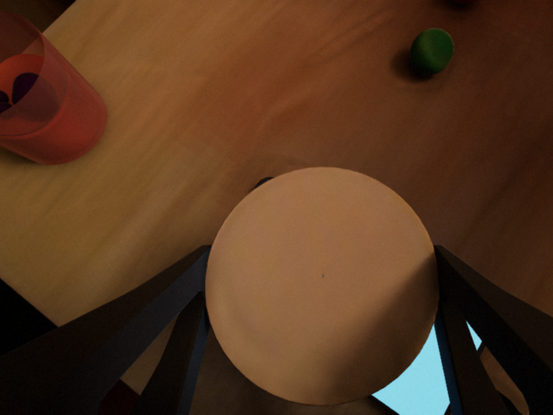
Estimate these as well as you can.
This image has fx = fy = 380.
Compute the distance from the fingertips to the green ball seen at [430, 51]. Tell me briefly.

It measures 17.3 cm.

